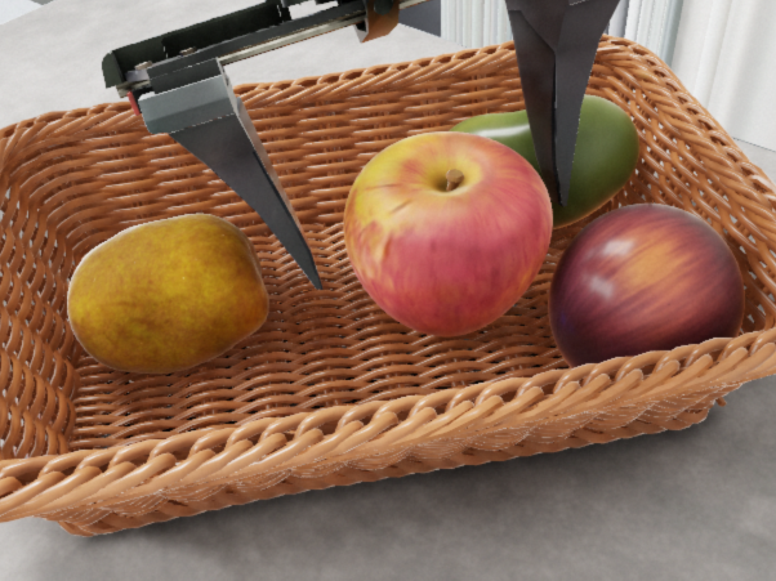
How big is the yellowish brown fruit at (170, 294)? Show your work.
Actual span ≈ 6.8 cm
Opposite edges: (69, 319), (261, 273)
Apparent span = √((261 - 69)² + (319 - 273)²) = 197 px
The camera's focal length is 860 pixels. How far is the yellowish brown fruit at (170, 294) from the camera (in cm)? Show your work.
Distance = focal length × actual span / apparent span = 860 × 6.8 / 197 = 29.7 cm
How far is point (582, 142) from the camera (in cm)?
33.3
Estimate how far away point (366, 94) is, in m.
0.383
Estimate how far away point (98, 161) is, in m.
0.370
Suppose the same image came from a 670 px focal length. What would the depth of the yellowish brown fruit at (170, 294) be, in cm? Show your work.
Distance = focal length × actual span / apparent span = 670 × 6.8 / 197 = 23.1 cm
